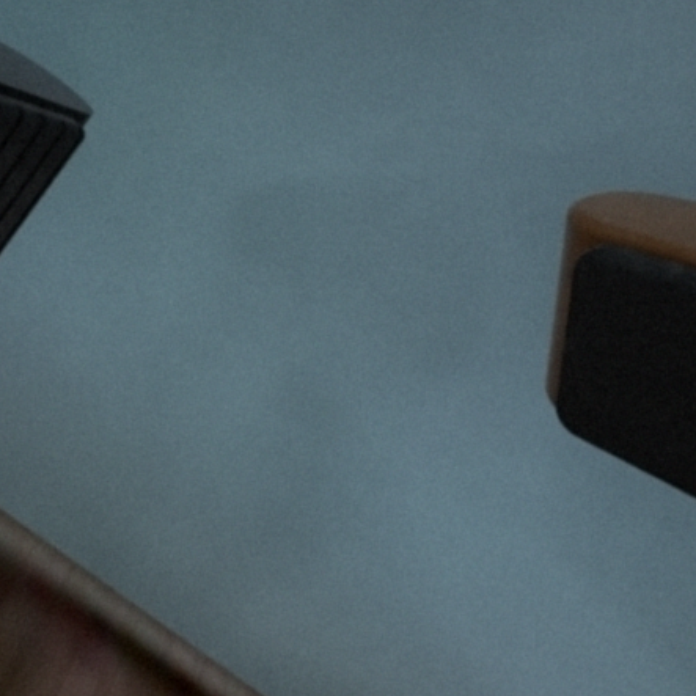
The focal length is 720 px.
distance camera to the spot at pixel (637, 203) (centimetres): 7.9
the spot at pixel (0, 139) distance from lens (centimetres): 6.2
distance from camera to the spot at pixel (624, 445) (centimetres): 7.7
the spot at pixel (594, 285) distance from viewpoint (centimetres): 7.2
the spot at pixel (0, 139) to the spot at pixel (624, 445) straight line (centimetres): 6.7
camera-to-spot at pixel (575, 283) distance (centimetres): 7.4
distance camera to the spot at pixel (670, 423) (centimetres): 7.2
